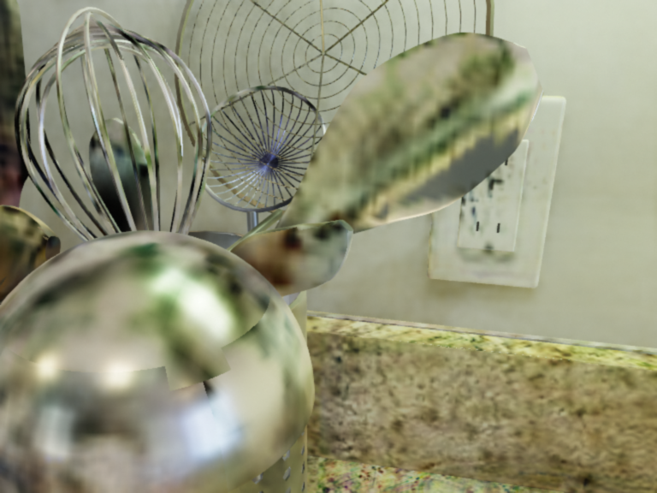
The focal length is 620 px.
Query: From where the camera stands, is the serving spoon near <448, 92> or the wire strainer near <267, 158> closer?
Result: The serving spoon is closer to the camera.
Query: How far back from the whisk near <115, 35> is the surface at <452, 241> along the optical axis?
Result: The surface at <452, 241> is farther by 14.8 centimetres.
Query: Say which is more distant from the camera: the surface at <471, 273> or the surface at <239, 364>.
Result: My answer is the surface at <471, 273>.
